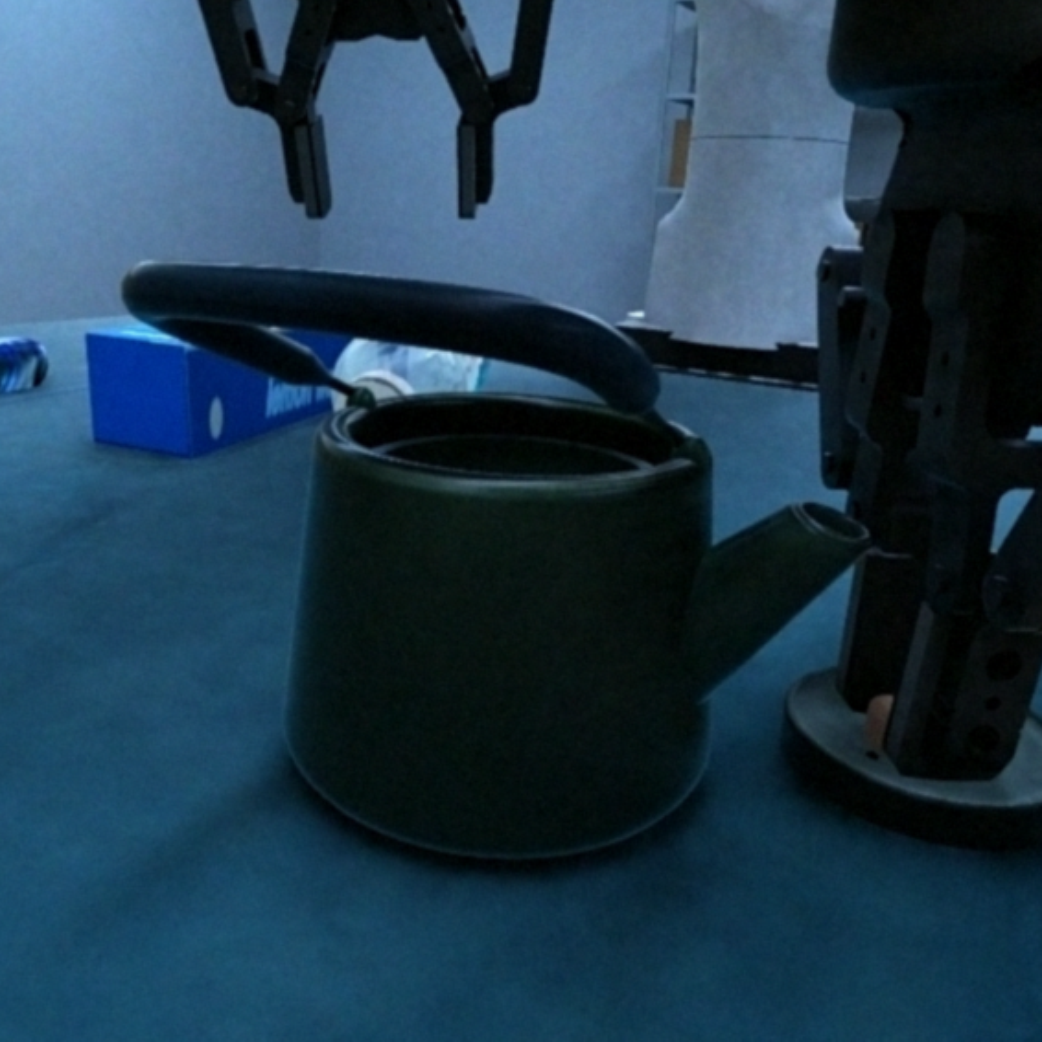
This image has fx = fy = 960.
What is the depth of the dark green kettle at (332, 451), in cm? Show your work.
Physical span: about 12.8 cm
Edges: (121, 280), (708, 754)
Span in the image = sqrt((708 - 121)^2 + (754 - 280)^2) = 754 px
Depth = focal length * physical span / span in the image = 960 * 12.8 / 754 = 16.3 cm
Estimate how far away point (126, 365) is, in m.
0.402
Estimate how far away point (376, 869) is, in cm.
16.5
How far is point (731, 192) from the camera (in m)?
0.665
